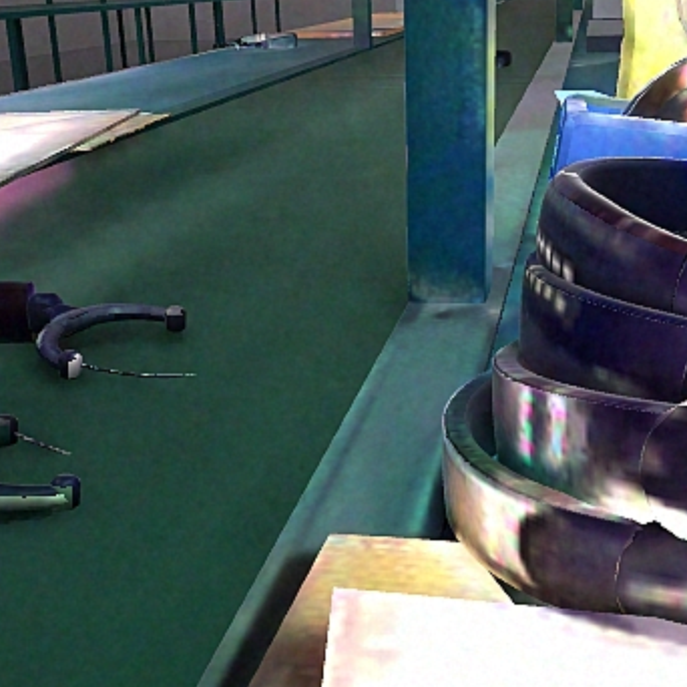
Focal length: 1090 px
Range to the spot at pixel (589, 103)? Round it. Spell it out. -> fifty centimetres
From where this photo was taken, how far away is the spot at pixel (623, 507)? Round it. Spell it out. -> twenty-four centimetres
Please report the distance between the lens and the spot at pixel (442, 677). Round it. Spell it out. -> twenty-two centimetres
Find the distance between the spot at pixel (242, 157) and the camera. Round it. Spell it out. -> one hundred three centimetres
Depth-wise, how much farther is the spot at pixel (256, 153) than the spot at pixel (157, 354)? Round it. Spell it out. -> fifty-five centimetres
camera to the spot at pixel (625, 282) distance pls
Round it. Spell it out. -> twenty-seven centimetres
